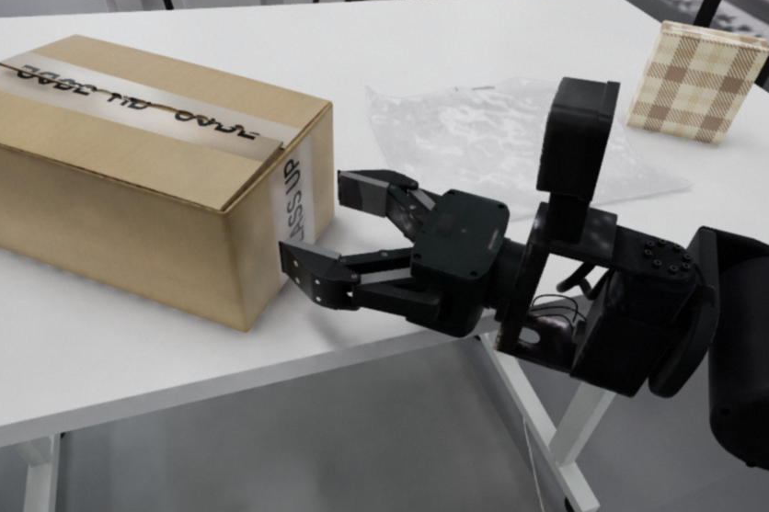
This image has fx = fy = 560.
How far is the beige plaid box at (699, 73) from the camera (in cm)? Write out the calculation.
True size ≈ 10.8 cm
Edge pixels: (685, 138), (709, 28)
Size in the image = √((709 − 685)² + (138 − 28)²) = 113 px
Distance = focal length × true size ÷ size in the image = 560 × 10.8 ÷ 113 = 53.5 cm
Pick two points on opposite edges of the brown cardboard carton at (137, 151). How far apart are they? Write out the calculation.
True size ≈ 17.2 cm
Edge pixels: (100, 282), (165, 56)
Size in the image = √((165 − 100)² + (282 − 56)²) = 235 px
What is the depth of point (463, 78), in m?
0.66
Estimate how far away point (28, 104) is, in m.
0.36
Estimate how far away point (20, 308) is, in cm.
37.8
